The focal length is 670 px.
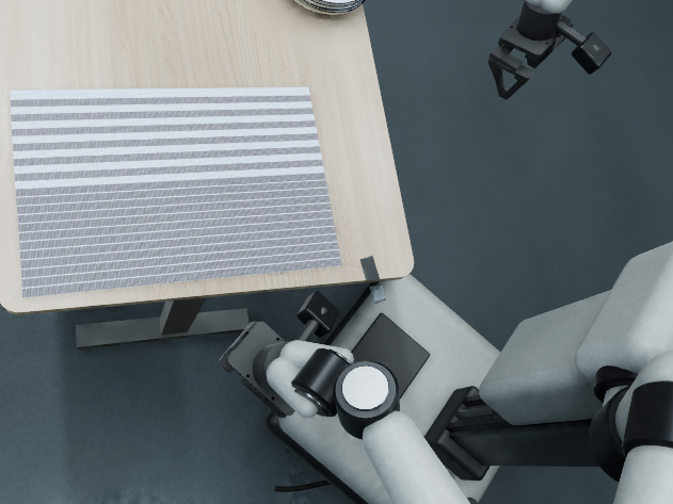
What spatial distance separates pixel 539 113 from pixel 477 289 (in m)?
0.636

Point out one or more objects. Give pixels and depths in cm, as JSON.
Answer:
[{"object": "striped placemat", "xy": [155, 202], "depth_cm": 95.8}]

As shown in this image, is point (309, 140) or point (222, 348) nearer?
point (309, 140)

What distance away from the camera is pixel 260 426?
157.1 centimetres

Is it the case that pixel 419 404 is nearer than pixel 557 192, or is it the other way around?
pixel 419 404

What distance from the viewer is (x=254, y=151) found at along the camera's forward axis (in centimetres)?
102.9

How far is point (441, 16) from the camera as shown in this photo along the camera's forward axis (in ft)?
6.892

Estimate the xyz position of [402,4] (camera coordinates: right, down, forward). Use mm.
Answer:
(202, -756, 2068)

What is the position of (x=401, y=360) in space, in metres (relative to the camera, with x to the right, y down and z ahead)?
(0.145, 0.243, 1.504)

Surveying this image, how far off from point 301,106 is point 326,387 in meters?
0.546

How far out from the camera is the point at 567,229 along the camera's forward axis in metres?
2.011

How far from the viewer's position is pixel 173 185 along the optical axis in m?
0.973

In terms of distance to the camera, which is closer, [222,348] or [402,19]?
[222,348]

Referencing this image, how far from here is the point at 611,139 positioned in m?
2.168

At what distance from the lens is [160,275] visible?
0.930 meters

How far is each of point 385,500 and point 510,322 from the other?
66.8 cm

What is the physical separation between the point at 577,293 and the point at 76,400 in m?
1.375

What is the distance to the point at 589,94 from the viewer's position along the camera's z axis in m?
2.195
